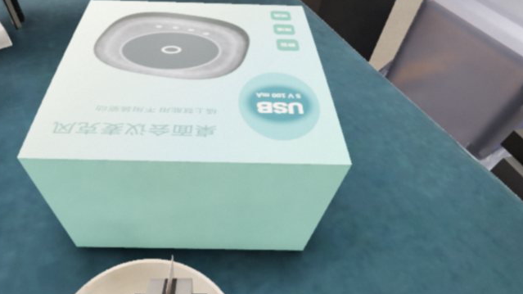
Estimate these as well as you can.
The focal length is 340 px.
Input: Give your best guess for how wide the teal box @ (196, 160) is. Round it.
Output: around 16 centimeters
